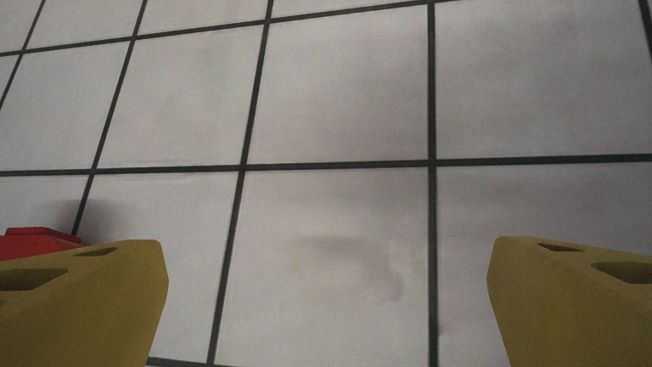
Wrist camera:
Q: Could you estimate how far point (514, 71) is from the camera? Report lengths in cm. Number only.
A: 20.7
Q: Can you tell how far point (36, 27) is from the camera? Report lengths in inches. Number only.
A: 12.7
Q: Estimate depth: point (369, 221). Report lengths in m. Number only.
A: 0.198
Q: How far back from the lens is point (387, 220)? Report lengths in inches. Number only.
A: 7.7
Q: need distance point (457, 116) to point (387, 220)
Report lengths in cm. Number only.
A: 6.3
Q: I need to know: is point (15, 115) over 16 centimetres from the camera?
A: Yes.
